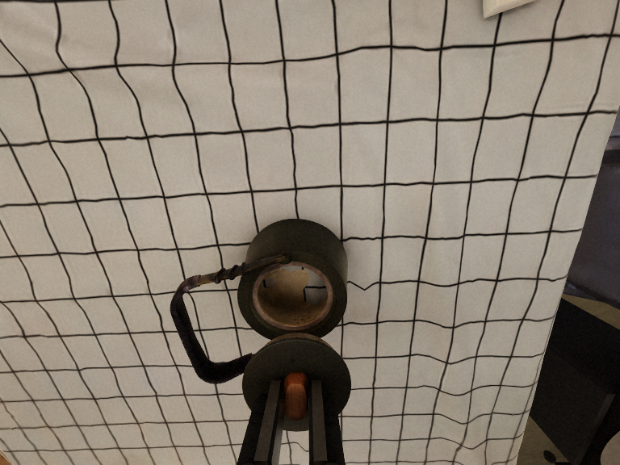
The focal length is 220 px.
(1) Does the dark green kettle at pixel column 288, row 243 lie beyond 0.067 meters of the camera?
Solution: Yes.
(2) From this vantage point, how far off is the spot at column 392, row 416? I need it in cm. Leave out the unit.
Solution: 27.5
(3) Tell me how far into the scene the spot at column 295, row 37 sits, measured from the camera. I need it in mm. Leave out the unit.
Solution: 155
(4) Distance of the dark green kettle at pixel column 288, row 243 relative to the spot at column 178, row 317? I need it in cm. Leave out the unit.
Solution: 8.1
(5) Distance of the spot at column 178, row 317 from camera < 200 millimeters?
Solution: Yes.
